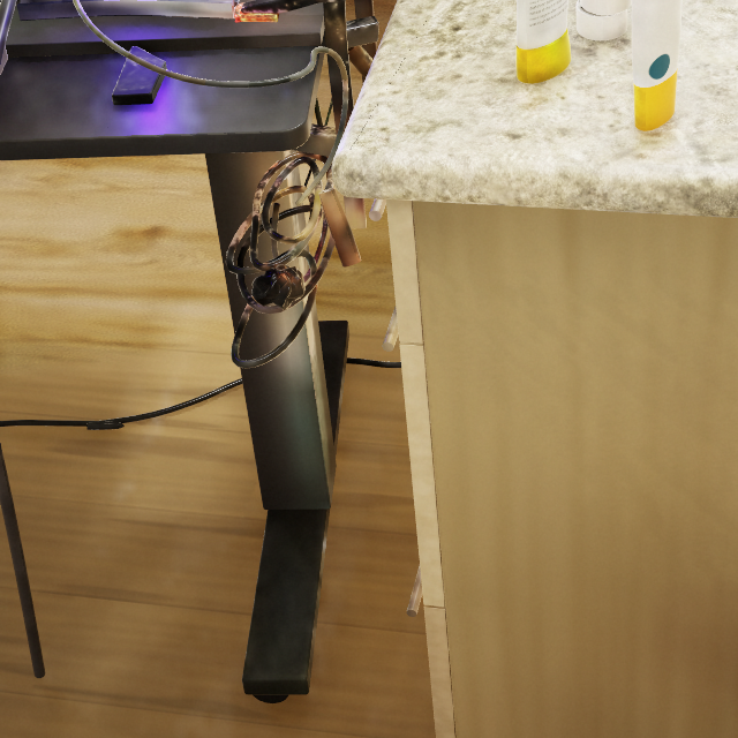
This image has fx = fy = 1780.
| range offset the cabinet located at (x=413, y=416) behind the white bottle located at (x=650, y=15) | 0.24 meters |
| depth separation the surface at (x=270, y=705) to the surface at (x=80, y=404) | 0.42 meters |
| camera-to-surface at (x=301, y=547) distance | 2.01 meters |
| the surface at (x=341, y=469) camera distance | 2.21 meters |
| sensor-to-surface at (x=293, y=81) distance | 1.51 meters |
